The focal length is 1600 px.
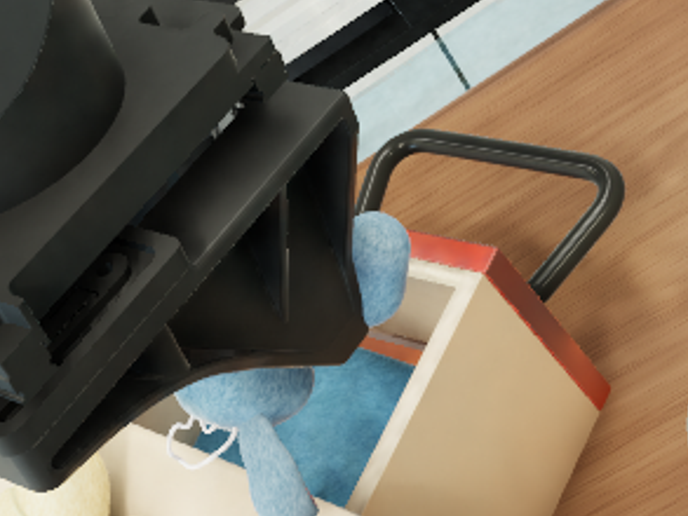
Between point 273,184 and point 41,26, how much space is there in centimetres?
11.5

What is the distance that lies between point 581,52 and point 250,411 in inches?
9.99

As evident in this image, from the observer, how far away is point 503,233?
1.814 feet

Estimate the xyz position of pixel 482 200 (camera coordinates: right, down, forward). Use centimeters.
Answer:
(4.9, -2.0, 56.6)

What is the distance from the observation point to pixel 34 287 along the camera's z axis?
0.272 meters

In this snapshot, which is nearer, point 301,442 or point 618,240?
point 301,442

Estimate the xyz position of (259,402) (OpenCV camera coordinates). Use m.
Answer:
(-0.020, 0.034, 0.378)

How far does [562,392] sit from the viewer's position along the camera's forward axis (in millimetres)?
475

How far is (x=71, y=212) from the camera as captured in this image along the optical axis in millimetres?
276

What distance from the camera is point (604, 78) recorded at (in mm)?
567

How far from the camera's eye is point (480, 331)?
439 millimetres

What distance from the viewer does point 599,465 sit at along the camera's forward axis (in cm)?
48.4

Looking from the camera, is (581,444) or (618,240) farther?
(618,240)

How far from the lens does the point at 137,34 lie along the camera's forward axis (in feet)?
1.025

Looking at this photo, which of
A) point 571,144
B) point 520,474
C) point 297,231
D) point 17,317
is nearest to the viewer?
point 17,317

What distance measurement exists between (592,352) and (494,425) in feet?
0.226

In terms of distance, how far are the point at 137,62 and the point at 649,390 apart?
0.787 feet
